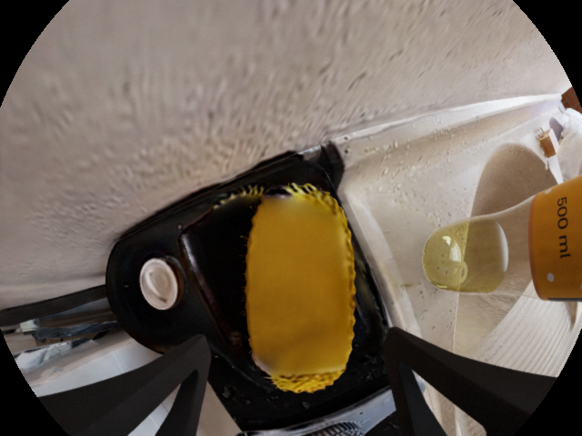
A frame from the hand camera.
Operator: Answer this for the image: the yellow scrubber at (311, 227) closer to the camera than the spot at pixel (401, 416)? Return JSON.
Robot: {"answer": false}
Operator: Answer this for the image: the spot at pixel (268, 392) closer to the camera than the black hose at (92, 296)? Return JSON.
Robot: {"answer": true}
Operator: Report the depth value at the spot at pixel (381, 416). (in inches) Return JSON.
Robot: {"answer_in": 4.2}
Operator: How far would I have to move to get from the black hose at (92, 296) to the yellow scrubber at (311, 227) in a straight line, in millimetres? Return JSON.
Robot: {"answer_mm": 248}
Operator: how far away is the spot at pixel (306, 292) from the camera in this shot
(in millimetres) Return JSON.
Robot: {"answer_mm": 102}
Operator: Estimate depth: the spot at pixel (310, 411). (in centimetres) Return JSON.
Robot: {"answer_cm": 12.7}
